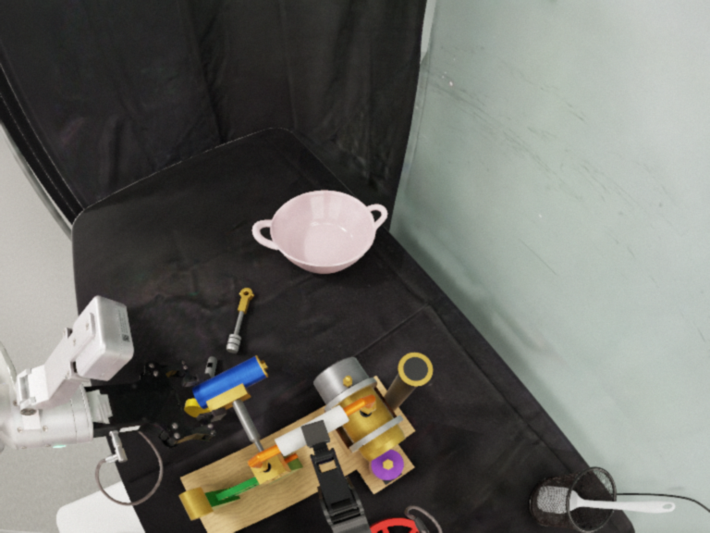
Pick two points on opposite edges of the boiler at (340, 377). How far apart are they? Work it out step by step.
Physical size ~ 5.4 cm
Endpoints: (318, 391), (360, 365)
Size in pixels = sqrt((360 - 318)**2 + (391 - 365)**2) = 49 px
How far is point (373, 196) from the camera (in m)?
1.049
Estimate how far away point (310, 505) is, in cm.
35.9
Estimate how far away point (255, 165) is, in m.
0.722
